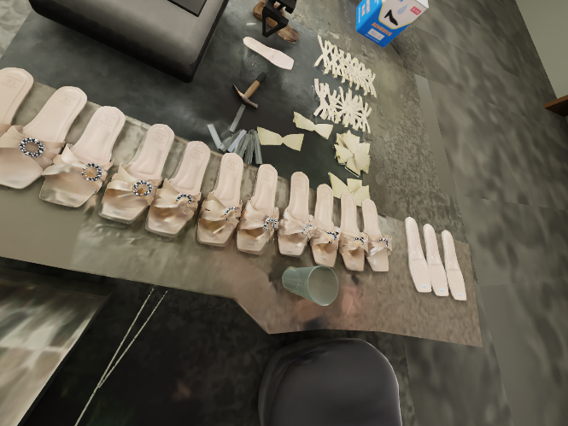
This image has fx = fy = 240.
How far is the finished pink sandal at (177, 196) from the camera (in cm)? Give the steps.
Real size ≈ 25.1 cm
Endpoints: (159, 234), (204, 144)
Size in pixels = √((204 − 159)² + (234 − 144)²) = 101 px
Depth = focal length × real size ÷ size in pixels = 240 × 25.1 ÷ 101 = 59.6 cm
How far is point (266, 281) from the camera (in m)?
0.61
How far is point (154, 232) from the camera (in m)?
0.53
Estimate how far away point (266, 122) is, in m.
0.98
